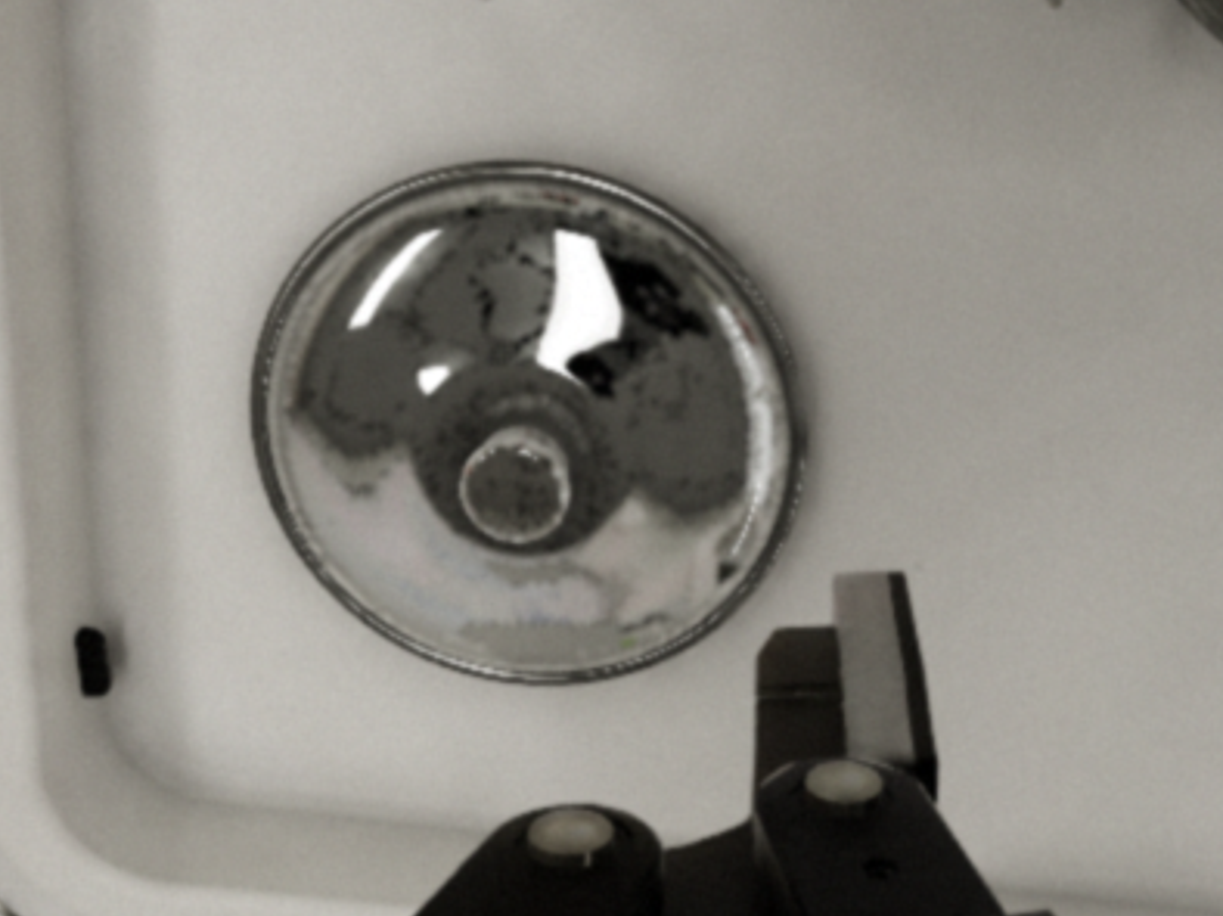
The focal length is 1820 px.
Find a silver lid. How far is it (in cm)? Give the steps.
Location: (613, 364)
Endpoints: (276, 296), (781, 549)
Apparent span = √((781 - 276)² + (549 - 296)²) = 565 px
Real span ≈ 9.3 cm
Depth = focal length · real span / apparent span = 1820 · 9.3 / 565 = 30.0 cm
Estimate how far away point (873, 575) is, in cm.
16.1
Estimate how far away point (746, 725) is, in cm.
33.4
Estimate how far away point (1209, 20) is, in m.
0.236
